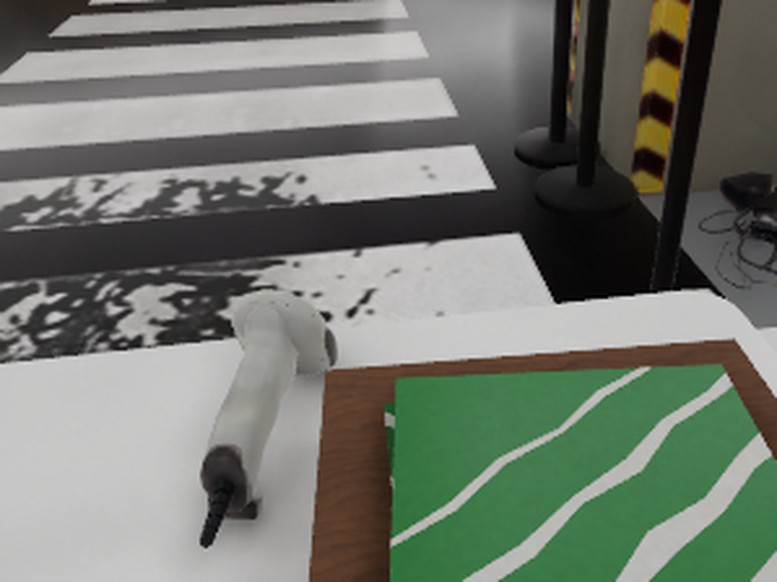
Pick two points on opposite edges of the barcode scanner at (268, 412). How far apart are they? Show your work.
Actual size ≈ 14.4 cm
Endpoints: (246, 519), (293, 296)
Size in the image = √((293 - 246)² + (519 - 296)²) = 228 px
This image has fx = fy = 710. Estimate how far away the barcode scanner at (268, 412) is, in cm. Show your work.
Depth = focal length × actual size / size in the image = 710 × 14.4 / 228 = 44.8 cm
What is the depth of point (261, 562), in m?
0.410
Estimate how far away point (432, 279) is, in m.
2.035
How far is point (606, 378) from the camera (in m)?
0.323
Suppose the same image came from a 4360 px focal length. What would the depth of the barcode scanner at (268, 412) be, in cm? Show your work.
Depth = focal length × actual size / size in the image = 4360 × 14.4 / 228 = 275.4 cm
